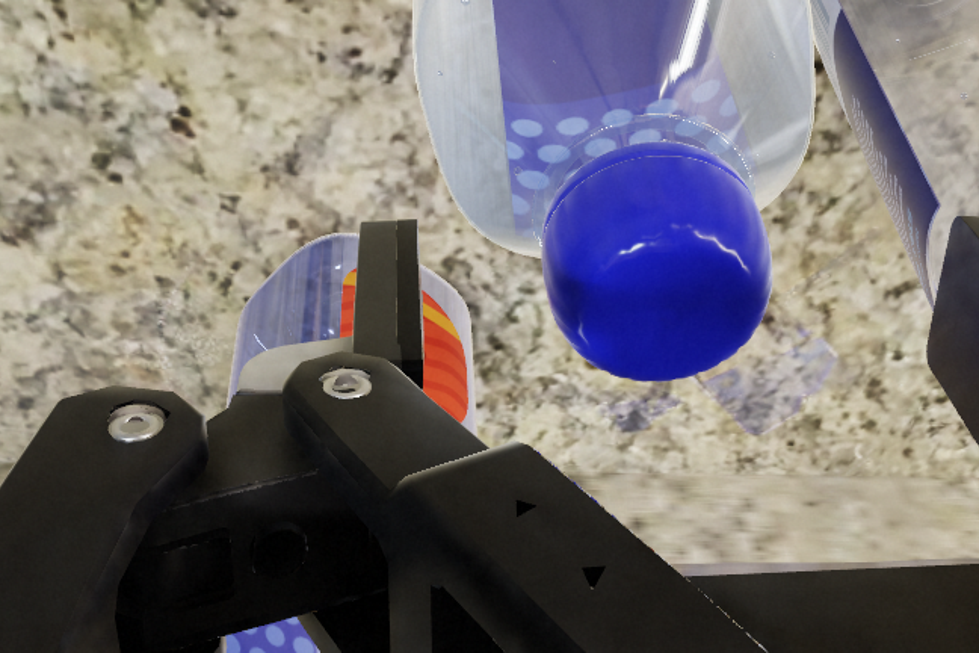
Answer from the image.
How far should I advance the hand so its fingertips are level with the spot at 103,154? Round it. Spell it out. Twenty centimetres
How big is the gap between the gripper tips and the spot at 827,168? Round it. Spell it out. Twenty-three centimetres
If I wanted my jaws lined up with the spot at 103,154, how far would I slide sideways? Round it. Spell it out. Twelve centimetres to the left
